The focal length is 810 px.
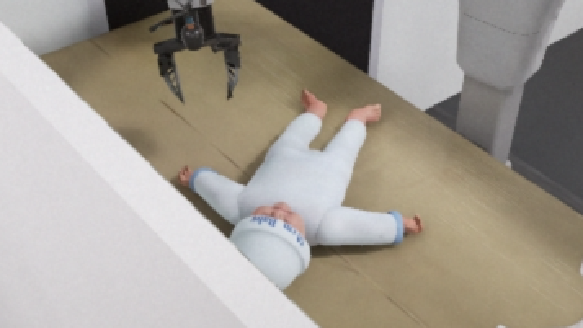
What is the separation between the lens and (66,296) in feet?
3.344

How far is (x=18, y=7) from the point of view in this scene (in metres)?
1.759

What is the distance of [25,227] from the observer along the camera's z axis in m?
1.037

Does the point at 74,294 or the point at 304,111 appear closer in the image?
the point at 74,294

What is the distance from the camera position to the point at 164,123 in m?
1.660

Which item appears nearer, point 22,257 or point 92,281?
point 92,281

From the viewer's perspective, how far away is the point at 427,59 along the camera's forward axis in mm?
2814

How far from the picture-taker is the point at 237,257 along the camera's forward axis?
613mm

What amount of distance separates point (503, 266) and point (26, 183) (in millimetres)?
803

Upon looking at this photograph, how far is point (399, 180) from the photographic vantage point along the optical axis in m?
1.527

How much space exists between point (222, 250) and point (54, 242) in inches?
15.24

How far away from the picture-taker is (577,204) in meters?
2.583

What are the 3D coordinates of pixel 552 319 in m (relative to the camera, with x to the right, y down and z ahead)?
(0.421, 0.249, 1.269)

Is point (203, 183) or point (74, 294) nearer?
point (74, 294)

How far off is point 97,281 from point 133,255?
167mm

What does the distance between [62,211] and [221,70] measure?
99.8 centimetres

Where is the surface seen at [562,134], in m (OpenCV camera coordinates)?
(0.975, -0.106, 2.865)
